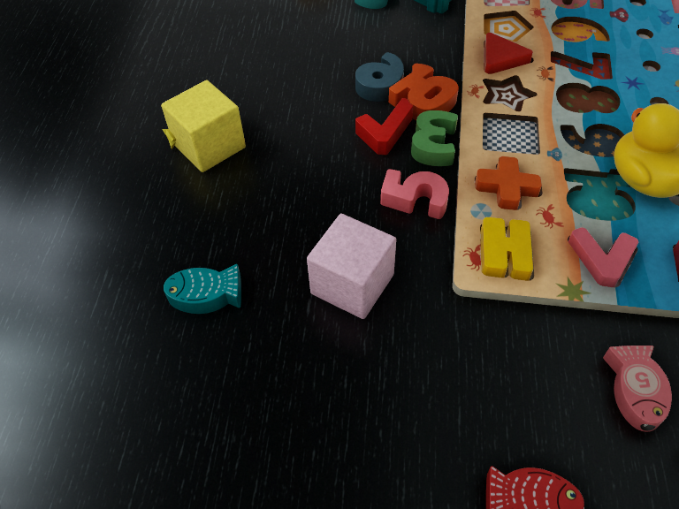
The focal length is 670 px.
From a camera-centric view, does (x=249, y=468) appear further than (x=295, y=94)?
No

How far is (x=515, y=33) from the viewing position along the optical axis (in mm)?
485

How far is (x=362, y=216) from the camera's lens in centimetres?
39.0

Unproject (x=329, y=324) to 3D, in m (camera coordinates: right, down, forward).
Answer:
(-0.005, 0.037, 0.348)

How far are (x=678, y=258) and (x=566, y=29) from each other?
0.694 feet

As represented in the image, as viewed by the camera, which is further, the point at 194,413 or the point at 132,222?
the point at 132,222

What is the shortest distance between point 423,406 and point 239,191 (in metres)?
0.172

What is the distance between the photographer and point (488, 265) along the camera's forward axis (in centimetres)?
35.1

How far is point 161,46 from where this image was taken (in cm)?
48.9

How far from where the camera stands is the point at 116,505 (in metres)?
0.296

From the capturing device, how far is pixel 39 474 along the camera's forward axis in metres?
0.305

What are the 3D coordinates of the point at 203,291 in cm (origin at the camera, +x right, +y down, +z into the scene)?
(-7.1, 1.9, 34.9)

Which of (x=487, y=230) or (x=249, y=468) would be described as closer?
(x=249, y=468)

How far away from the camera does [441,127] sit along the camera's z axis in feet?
1.360

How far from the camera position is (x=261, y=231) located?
1.265ft

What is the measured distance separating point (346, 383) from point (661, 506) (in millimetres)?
149

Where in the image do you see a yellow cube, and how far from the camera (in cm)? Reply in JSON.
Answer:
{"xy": [200, 114], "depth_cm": 39.4}

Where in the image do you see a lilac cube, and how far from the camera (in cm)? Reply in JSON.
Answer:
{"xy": [348, 254], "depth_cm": 33.2}

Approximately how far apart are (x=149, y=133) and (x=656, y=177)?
1.011 feet
